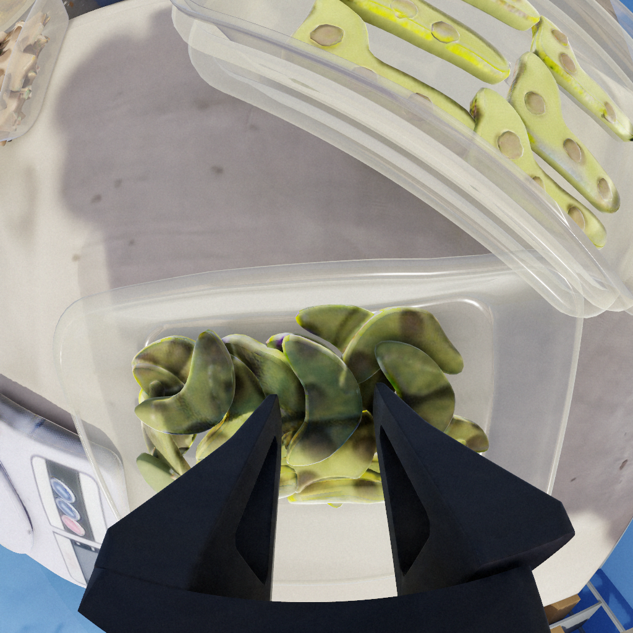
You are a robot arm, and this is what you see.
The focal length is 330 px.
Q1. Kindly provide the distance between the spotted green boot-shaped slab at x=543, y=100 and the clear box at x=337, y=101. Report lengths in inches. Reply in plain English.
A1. The real-world distance between the spotted green boot-shaped slab at x=543, y=100 and the clear box at x=337, y=101 is approximately 3.2 inches.

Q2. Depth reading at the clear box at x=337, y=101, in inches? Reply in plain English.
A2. Relative to the camera, the clear box at x=337, y=101 sits at a depth of 2.6 inches.

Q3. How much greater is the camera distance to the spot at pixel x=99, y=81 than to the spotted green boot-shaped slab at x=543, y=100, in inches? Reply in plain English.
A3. The camera's distance to the spot at pixel x=99, y=81 is greater than its distance to the spotted green boot-shaped slab at x=543, y=100 by 1.4 inches.

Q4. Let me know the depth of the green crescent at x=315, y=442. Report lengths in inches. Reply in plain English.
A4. The green crescent at x=315, y=442 sits 4.4 inches from the camera.

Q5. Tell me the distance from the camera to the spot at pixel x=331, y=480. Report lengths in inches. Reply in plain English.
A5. From the viewpoint of this photo, the spot at pixel x=331, y=480 is 4.6 inches away.

